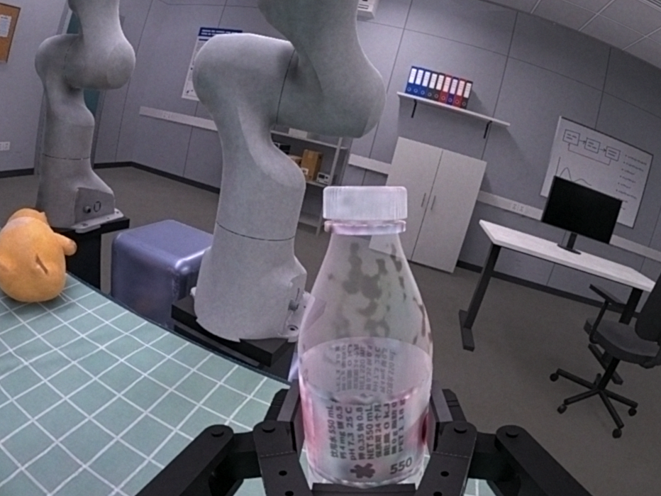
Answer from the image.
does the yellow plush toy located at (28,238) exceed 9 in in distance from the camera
yes

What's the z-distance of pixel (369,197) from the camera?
12.7 cm

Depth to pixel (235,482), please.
11.9 cm

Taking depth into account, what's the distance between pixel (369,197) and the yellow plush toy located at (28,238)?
49.4 cm

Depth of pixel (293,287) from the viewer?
53.4 cm

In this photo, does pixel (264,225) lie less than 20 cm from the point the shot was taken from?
no

